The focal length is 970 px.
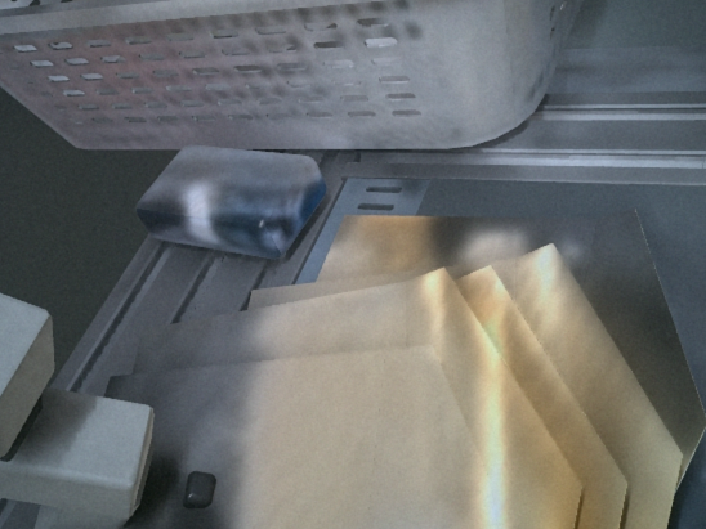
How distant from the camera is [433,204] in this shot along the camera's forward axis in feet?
1.385

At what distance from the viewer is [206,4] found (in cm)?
38.3

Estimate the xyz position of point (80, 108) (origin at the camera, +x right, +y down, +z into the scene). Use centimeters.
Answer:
(-14.1, -8.1, 50.4)

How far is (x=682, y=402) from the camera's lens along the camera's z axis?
0.944ft

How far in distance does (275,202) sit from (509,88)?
110mm

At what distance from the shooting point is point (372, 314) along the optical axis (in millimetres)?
362

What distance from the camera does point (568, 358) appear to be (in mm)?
321

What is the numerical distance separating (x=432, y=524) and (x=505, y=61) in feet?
0.641

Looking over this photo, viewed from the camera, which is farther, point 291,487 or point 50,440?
point 291,487

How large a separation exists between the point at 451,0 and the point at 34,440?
21.0cm

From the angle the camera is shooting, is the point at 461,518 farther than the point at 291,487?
No

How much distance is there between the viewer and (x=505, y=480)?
0.929ft

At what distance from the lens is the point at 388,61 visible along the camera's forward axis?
0.499 m

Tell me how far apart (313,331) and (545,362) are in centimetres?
9.5

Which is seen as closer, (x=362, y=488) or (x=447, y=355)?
(x=362, y=488)

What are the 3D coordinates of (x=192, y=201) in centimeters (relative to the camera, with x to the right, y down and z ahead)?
(-7.1, -2.8, 43.3)

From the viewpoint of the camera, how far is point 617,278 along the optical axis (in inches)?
13.74
